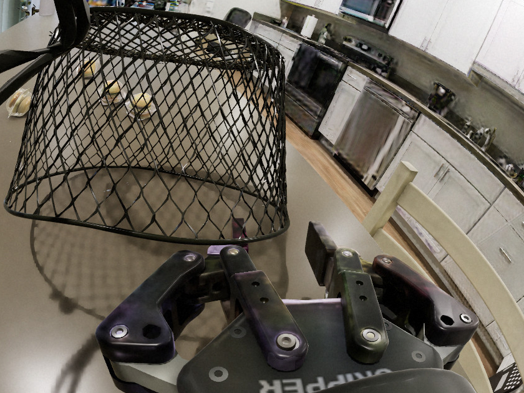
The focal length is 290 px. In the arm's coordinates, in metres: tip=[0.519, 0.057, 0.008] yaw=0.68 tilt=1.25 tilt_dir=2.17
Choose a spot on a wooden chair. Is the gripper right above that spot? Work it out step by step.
Wooden chair: pixel (406, 196)
Going straight down, the gripper lands at: (246, 285)
Gap right in the image ≈ 0.287 m
Gap up in the image ≈ 0.217 m
Image right, in the arm's axes = (cos(yaw), sin(yaw)) = (cos(0.68), sin(0.68)) = (0.778, 0.629)
Image up, in the arm's axes = (-sin(yaw), cos(yaw)) = (-0.629, 0.778)
Move = gap right × image right + gap up × image up = 0.287 × (0.778, 0.629) + 0.217 × (-0.629, 0.778) = (0.087, 0.349) m
Goal = tip + move = (0.519, 0.057) + (0.087, 0.349) = (0.606, 0.406) m
Length of the move = √(0.087² + 0.349²) = 0.360 m
Lined up (within 0.02 m)? 0.360 ≥ 0.02, so no
